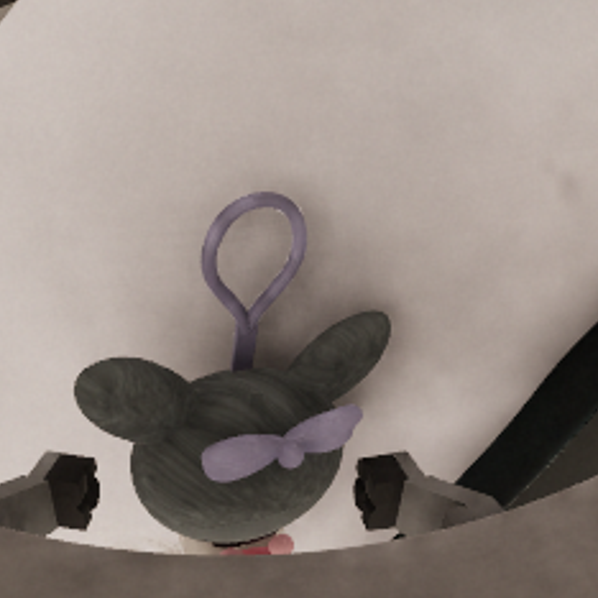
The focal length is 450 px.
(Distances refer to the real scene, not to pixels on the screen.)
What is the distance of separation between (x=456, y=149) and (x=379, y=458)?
0.091m

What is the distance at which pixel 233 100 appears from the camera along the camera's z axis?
0.116 m

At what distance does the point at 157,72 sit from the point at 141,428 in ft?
0.318

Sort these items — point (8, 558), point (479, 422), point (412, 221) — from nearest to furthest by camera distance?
point (8, 558) < point (412, 221) < point (479, 422)

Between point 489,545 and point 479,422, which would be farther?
point 479,422

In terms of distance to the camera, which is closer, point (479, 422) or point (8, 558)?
point (8, 558)

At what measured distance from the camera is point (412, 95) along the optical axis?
0.373ft

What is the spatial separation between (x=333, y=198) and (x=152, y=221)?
0.056m

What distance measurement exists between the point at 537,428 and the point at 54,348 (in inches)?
6.90

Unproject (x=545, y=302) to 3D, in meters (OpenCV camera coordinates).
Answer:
(0.082, 0.006, 0.138)

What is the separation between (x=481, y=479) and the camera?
156 millimetres

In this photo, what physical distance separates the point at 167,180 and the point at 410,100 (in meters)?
0.075

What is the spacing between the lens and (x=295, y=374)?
4.86 inches

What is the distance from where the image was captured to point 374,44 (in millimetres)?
108

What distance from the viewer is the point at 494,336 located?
0.144 metres

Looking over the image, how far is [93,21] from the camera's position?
0.350 ft

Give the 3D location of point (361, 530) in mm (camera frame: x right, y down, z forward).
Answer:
(30, 105, 186)

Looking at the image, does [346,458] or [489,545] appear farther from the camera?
[346,458]

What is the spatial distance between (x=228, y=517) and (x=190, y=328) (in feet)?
0.210

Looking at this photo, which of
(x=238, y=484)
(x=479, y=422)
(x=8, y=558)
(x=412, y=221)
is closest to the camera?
(x=8, y=558)

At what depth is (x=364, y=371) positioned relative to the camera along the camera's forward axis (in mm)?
128

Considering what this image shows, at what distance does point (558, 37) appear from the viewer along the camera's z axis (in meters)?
0.104

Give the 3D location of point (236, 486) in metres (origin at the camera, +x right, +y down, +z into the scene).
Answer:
(-0.013, 0.047, 0.105)
